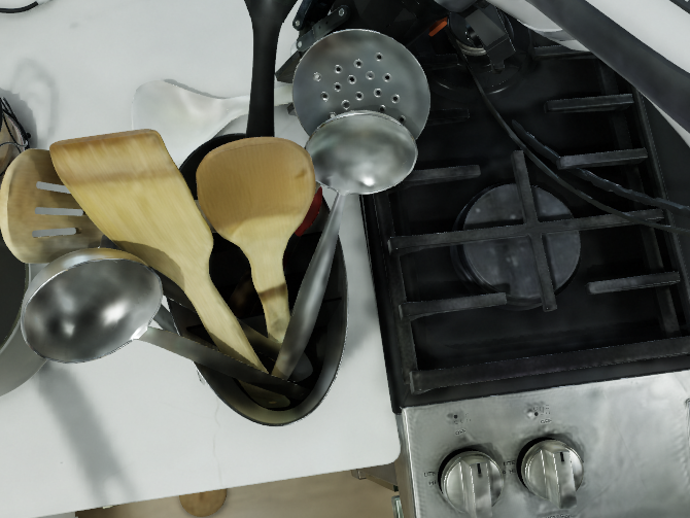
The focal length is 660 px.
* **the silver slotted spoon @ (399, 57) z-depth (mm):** 387
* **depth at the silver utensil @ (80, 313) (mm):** 375
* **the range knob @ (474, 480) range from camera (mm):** 525
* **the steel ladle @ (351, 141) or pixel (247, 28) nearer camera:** steel ladle @ (351, 141)
